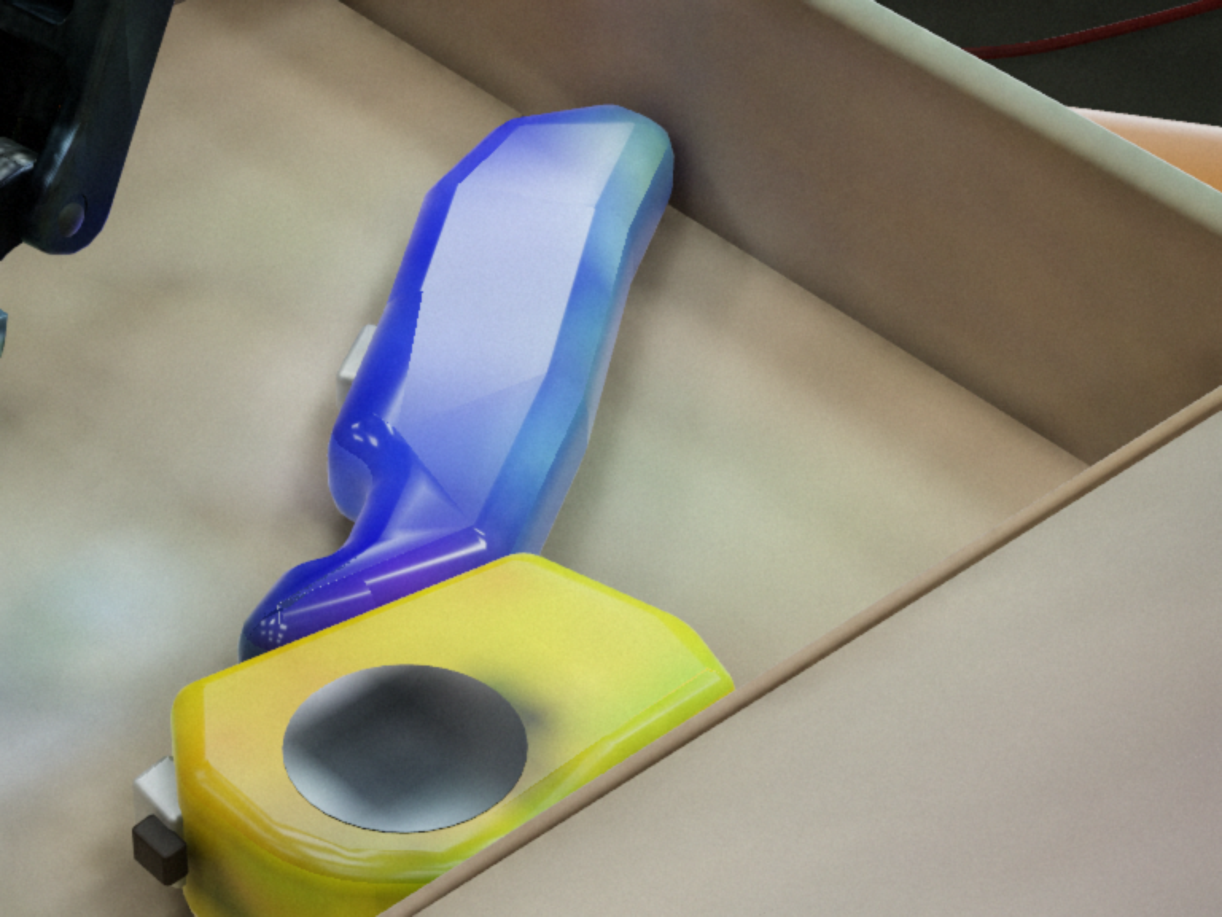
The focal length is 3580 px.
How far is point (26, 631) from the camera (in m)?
0.50
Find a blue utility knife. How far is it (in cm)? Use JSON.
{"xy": [532, 225], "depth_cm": 55.2}
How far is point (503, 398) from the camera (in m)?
0.52
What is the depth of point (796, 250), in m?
0.57
